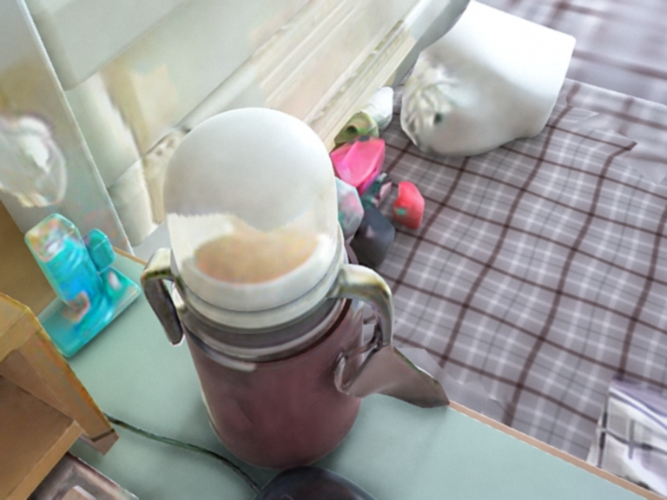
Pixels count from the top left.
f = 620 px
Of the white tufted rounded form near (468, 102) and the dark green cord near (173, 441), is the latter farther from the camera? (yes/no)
No.

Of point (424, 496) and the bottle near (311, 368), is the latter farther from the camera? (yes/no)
No.

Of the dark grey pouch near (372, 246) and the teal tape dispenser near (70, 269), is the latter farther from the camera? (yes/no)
No.

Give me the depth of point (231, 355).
26 centimeters.

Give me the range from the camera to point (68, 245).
36 centimeters.

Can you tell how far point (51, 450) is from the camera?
29 centimeters.

